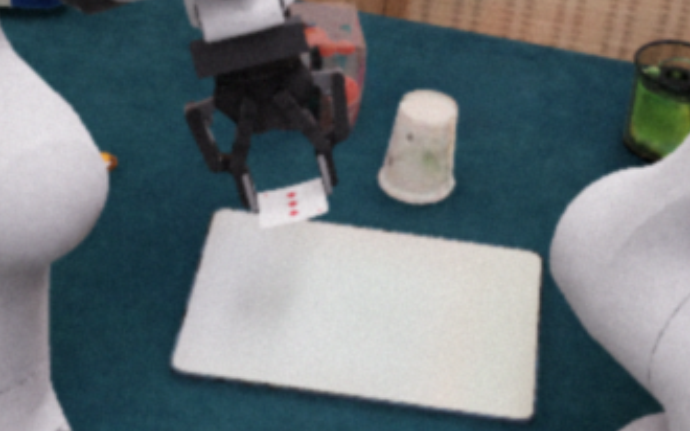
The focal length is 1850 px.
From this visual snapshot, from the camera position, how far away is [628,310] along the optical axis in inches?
42.07

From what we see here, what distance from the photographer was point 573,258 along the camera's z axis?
3.634ft

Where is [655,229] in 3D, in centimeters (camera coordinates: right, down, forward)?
(17.5, 0.8, 104.6)

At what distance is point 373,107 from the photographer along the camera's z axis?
1867mm

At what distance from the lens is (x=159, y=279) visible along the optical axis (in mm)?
1624

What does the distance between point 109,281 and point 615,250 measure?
2.147 ft

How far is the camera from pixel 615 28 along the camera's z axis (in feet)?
7.610

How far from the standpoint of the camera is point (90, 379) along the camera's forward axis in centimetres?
151.5

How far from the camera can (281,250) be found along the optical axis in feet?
5.451

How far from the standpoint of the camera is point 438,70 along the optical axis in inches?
76.11

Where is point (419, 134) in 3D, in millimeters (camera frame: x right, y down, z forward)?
(68, -74, 1707)
